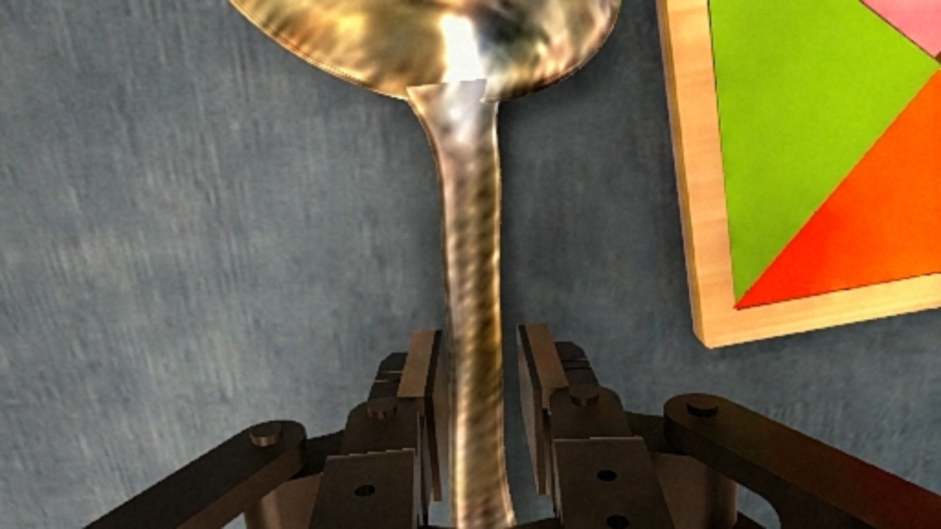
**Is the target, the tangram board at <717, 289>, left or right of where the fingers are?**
Right.

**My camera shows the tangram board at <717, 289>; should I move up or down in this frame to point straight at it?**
Up.

